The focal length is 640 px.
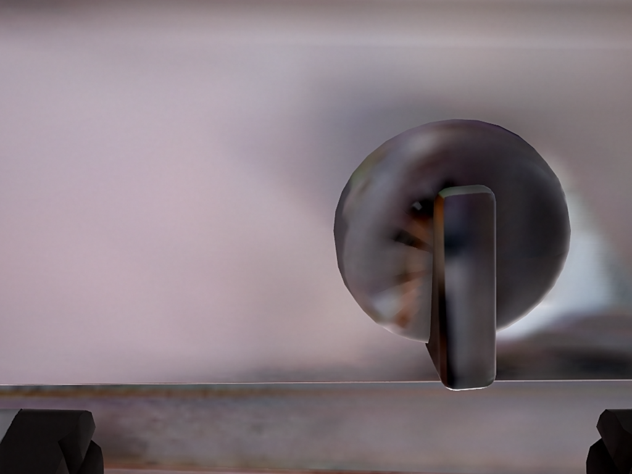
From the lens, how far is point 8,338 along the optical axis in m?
0.153

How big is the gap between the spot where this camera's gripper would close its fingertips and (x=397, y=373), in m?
0.064

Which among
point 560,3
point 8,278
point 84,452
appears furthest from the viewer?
point 8,278

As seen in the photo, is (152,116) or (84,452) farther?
(152,116)

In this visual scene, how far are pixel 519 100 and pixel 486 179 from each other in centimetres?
2.0

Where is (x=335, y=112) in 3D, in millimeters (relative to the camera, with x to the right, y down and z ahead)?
(4, -24, 124)

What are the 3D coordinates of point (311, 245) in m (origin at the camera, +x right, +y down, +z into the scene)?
(-0.001, 0.002, 0.141)

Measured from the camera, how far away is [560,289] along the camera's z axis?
0.150 meters

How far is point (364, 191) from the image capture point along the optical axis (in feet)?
0.398

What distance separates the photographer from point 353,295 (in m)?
0.131

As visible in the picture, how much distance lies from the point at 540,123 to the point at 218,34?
0.065 m

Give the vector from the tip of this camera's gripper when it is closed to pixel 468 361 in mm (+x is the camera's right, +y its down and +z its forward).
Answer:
(24, -7, 20)

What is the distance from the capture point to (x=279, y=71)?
0.392 ft

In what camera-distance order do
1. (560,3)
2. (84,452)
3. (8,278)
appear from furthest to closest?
1. (8,278)
2. (560,3)
3. (84,452)

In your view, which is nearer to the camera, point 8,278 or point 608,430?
point 608,430

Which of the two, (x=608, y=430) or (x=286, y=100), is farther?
(x=286, y=100)

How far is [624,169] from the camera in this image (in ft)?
0.437

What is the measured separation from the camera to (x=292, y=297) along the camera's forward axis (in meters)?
0.149

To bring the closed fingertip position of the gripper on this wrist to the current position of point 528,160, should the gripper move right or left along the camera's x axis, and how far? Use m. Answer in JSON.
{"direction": "right", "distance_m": 0.034}

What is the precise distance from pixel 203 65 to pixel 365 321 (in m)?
0.071

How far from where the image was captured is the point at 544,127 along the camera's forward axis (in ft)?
0.418

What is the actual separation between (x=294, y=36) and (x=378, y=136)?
0.084 ft

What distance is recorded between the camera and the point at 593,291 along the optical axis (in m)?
0.151

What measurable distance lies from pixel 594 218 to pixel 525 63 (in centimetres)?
4.1

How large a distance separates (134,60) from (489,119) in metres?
0.069

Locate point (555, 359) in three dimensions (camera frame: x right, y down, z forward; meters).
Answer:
(0.061, 0.031, 0.163)
